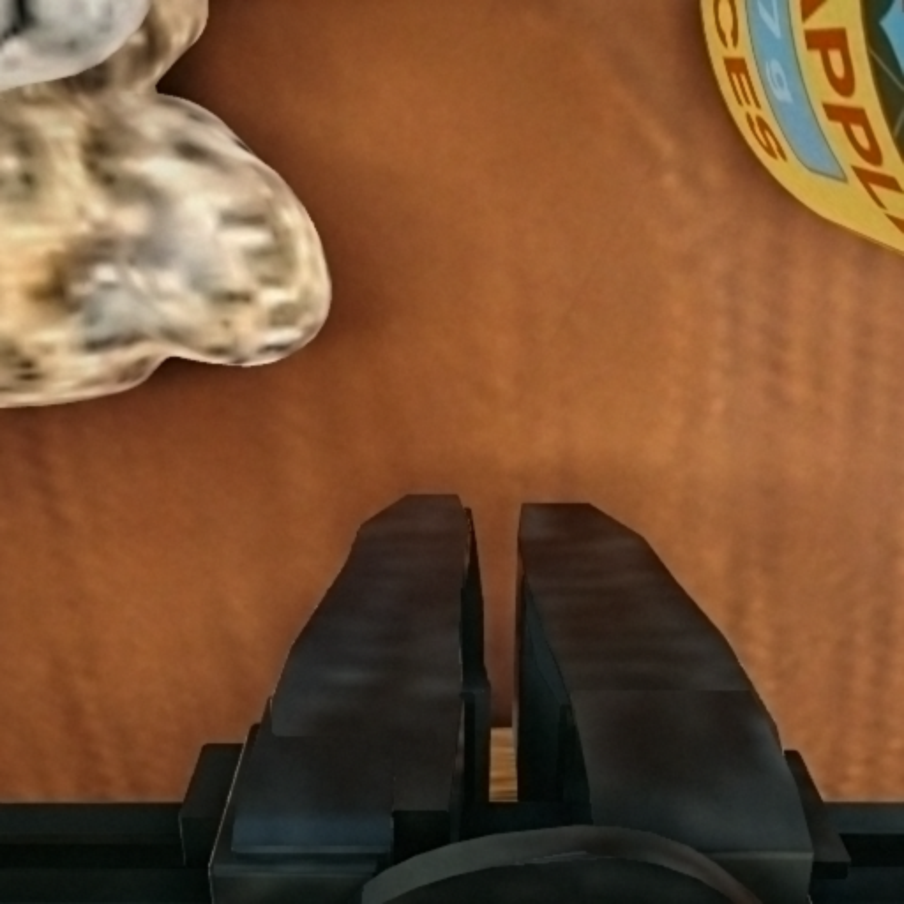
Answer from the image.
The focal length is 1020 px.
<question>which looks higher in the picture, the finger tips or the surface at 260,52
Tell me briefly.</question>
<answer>In the picture, the surface at 260,52 appears higher than the finger tips.</answer>
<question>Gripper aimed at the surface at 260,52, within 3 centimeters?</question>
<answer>Nope</answer>
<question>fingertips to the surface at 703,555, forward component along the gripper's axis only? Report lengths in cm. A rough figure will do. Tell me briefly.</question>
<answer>2 centimeters more.</answer>
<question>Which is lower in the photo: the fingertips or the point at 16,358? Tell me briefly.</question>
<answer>The fingertips are lower in the photo.</answer>
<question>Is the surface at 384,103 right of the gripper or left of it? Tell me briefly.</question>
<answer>Left, no doubt.</answer>
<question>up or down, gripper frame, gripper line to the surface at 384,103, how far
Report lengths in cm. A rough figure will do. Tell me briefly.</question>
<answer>Shift 5 centimeters up to line up.</answer>
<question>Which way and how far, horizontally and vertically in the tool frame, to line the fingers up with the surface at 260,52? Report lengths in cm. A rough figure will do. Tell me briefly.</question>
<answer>It's 3 centimeters left and 6 centimeters up.</answer>
